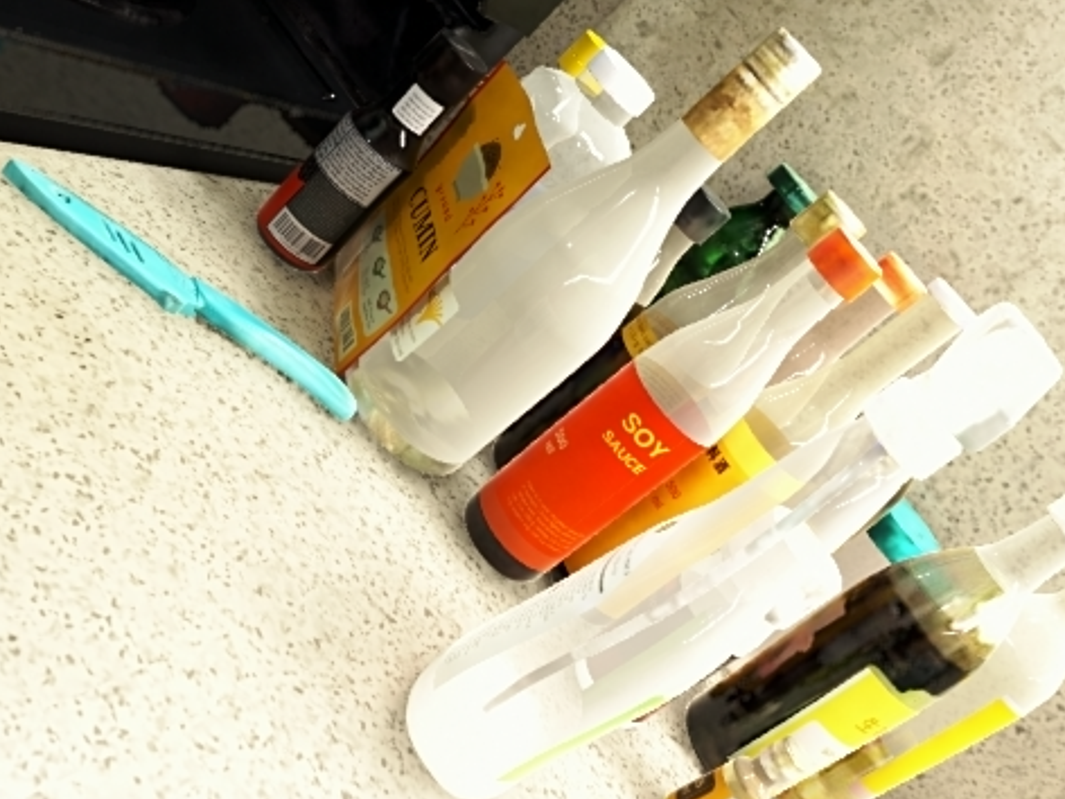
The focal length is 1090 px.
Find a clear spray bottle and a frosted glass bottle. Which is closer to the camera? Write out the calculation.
Clear spray bottle: pixel (493, 685), depth ≈ 41.4 cm
Frosted glass bottle: pixel (558, 251), depth ≈ 52.7 cm
Comparison: 41.4 < 52.7
Answer: clear spray bottle
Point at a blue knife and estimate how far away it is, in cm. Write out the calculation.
Location: (111, 235)
Edges: (2, 172), (353, 411)
Span in the image = √((353 - 2)² + (411 - 172)²) = 425 px
Real span ≈ 20.0 cm
Depth = focal length × real span / span in the image = 1090 × 20.0 / 425 = 51.3 cm
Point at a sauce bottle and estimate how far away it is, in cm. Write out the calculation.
Location: (693, 375)
Edges: (480, 555), (824, 280)
Span in the image = √((824 - 480)² + (555 - 280)²) = 440 px
Real span ≈ 22.3 cm
Depth = focal length × real span / span in the image = 1090 × 22.3 / 440 = 55.2 cm
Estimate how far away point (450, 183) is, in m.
0.607
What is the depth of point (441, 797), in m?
0.436
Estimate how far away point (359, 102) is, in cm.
73.1
